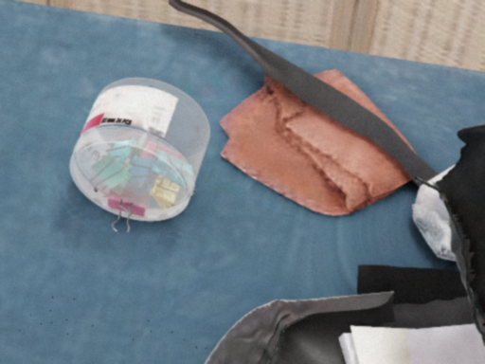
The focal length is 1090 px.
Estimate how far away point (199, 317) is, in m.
0.86
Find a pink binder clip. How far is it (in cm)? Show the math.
Pixel: (131, 208)
Opposite edges: (108, 201), (144, 212)
Apparent span = sqrt((144 - 108)^2 + (212 - 201)^2) = 38 px
True span ≈ 3.2 cm
Depth = focal length * true span / apparent span = 1090 * 3.2 / 38 = 91.8 cm
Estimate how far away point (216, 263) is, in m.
0.89
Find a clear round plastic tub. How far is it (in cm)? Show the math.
Pixel: (152, 110)
Opposite edges: (95, 99), (208, 142)
Apparent span = sqrt((208 - 95)^2 + (142 - 99)^2) = 121 px
True span ≈ 9.7 cm
Depth = focal length * true span / apparent span = 1090 * 9.7 / 121 = 87.4 cm
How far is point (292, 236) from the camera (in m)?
0.91
